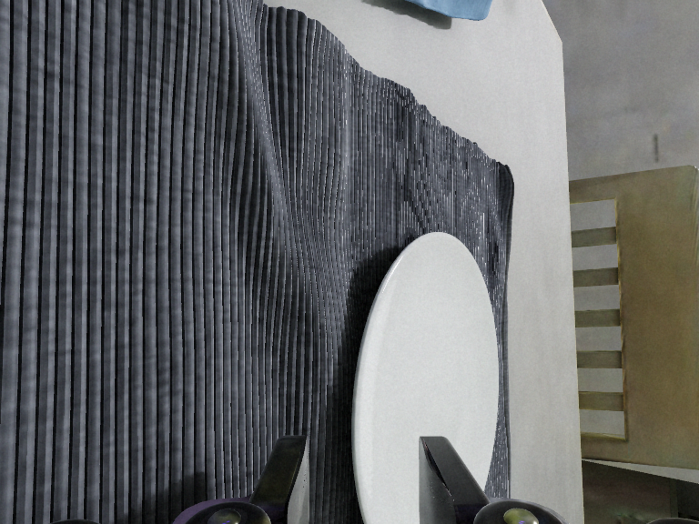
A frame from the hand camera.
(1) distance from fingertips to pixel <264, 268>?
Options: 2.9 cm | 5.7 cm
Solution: 5.7 cm
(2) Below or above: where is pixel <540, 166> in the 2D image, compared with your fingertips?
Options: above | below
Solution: above
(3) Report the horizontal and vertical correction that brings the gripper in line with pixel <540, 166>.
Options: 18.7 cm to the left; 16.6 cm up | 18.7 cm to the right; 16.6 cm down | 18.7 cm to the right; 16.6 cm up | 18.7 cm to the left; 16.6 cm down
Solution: 18.7 cm to the right; 16.6 cm up
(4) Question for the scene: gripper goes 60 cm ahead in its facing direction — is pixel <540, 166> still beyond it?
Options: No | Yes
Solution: No
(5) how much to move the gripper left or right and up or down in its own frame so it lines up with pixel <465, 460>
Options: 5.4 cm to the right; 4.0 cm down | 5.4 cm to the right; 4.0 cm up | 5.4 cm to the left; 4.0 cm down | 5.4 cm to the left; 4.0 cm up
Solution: 5.4 cm to the right; 4.0 cm down
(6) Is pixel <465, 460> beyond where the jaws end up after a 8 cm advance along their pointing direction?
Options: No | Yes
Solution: Yes
